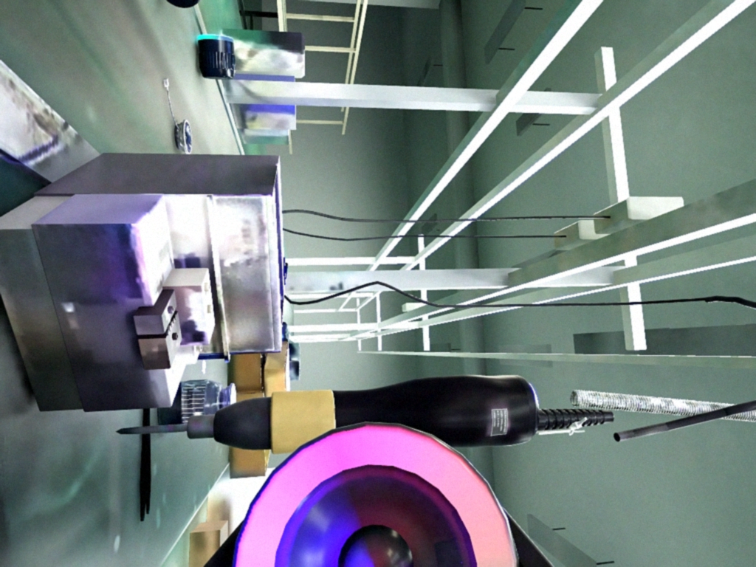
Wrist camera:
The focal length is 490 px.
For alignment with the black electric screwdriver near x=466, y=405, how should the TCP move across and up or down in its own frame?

2.0 inches right, then 2.6 inches down

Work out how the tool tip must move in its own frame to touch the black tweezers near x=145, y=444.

9.2 inches left, then 9.2 inches down, then 11.7 inches forward

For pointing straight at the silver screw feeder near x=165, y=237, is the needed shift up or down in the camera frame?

Up

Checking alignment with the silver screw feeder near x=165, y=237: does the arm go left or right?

Left

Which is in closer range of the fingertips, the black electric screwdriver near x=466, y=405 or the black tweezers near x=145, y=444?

The black electric screwdriver

